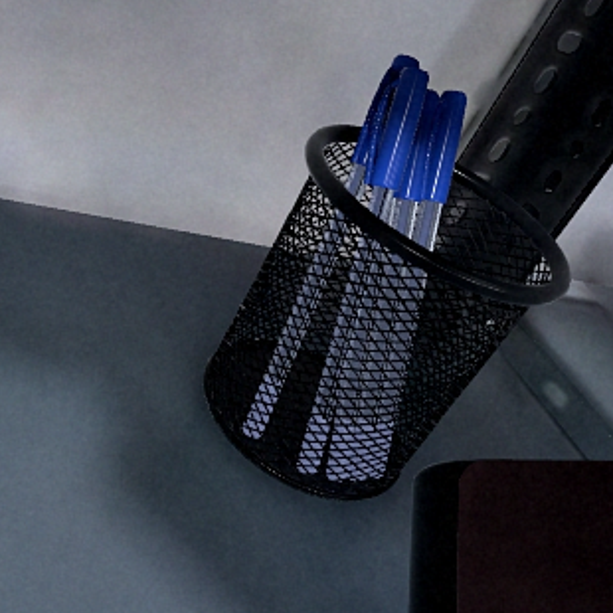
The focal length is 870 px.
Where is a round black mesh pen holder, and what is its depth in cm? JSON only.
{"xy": [226, 412], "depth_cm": 31.4}
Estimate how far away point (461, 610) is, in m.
0.08
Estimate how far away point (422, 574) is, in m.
0.09
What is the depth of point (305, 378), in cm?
35.1
